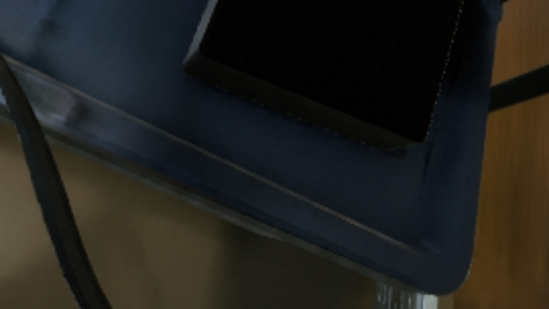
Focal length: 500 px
How distant is the power brick at [334, 9] from the spot at [334, 120]? No need to be exact. Write numbers in words. Two inches
Say which is nearer to the lens: the spot at [3, 106] or the spot at [224, 157]. The spot at [3, 106]
Given 5 inches, is the power brick at [334, 9] nearer the camera than that? Return a boolean. False
The spot at [275, 1] is how far from the camera? No need to be exact. Write numbers in words. Nine inches
